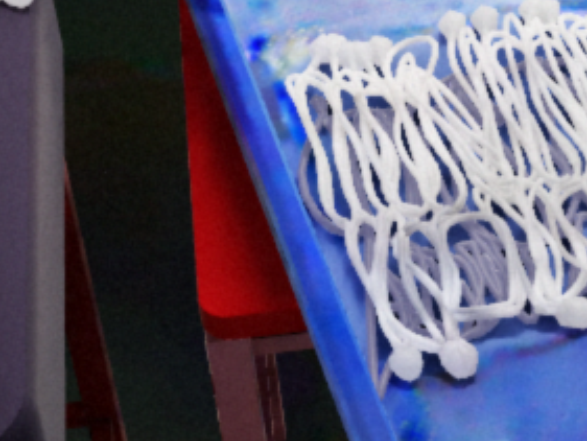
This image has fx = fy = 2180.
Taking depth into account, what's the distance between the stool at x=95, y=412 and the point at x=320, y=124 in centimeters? 42.3 centimetres
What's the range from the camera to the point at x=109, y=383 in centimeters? 147.9 centimetres
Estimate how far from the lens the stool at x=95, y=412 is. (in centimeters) 149.7 centimetres
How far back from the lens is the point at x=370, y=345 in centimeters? 103.1 centimetres
